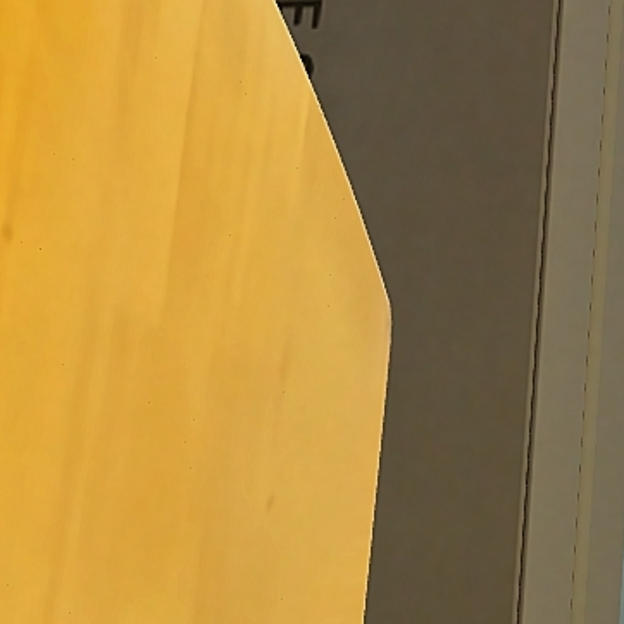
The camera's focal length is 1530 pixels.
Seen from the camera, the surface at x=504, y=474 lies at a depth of 144.8 centimeters.
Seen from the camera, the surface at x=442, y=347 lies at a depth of 148.1 centimeters.
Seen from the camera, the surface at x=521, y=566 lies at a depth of 143.8 centimeters.
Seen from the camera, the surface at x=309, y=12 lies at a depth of 156.3 centimeters.
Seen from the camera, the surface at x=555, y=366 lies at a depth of 149.6 centimeters.
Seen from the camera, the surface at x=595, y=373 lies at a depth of 164.4 centimeters.
